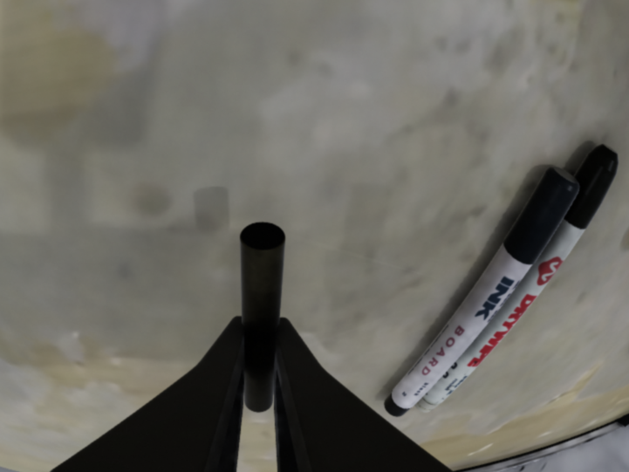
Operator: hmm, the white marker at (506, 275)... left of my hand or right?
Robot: right
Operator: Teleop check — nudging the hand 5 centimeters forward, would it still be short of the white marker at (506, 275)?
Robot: No.
